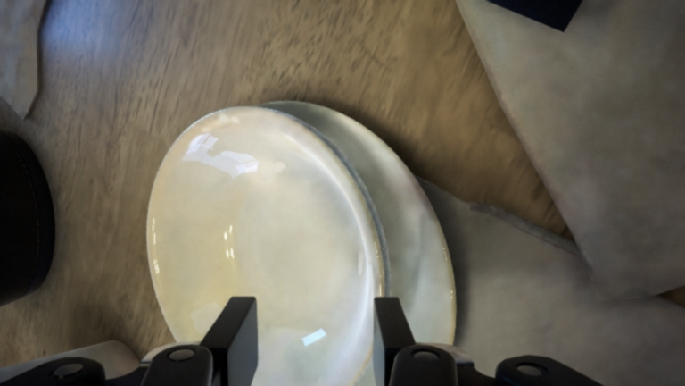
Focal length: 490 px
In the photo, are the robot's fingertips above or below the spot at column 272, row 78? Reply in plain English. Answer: The robot's fingertips appear below the spot at column 272, row 78 in the photo.
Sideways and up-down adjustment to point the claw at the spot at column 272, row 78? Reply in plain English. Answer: Translate 0.029 m left and 0.086 m up.
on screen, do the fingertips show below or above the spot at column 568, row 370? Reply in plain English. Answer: In the shot, the fingertips are above the spot at column 568, row 370.
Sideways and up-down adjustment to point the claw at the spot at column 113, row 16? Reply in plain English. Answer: Translate 0.140 m left and 0.132 m up.
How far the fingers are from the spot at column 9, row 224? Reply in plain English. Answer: 0.308 m, roughly.
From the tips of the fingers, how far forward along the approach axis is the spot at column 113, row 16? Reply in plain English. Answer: About 0.190 m.
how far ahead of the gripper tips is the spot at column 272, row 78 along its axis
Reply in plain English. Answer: About 0.121 m along the axis.
